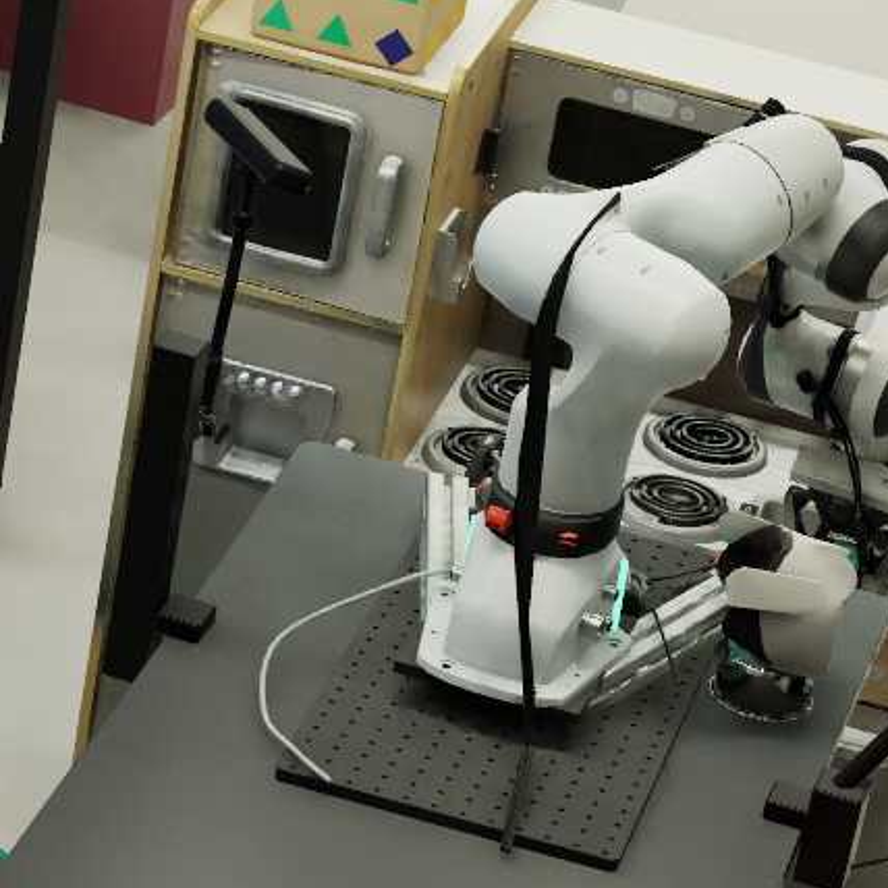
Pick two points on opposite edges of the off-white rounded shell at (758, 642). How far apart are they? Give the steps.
Real size ≈ 17.5 cm
Edge pixels: (735, 713), (795, 531)
Size in the image = √((795 − 735)² + (713 − 531)²) = 192 px
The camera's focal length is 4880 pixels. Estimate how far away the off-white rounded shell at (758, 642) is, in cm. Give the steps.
Distance = focal length × real size ÷ size in the image = 4880 × 17.5 ÷ 192 = 444.8 cm
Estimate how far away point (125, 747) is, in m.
4.156
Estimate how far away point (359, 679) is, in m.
4.313
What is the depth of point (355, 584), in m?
4.498
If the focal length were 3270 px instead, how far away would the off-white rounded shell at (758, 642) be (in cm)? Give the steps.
Distance = focal length × real size ÷ size in the image = 3270 × 17.5 ÷ 192 = 298.0 cm
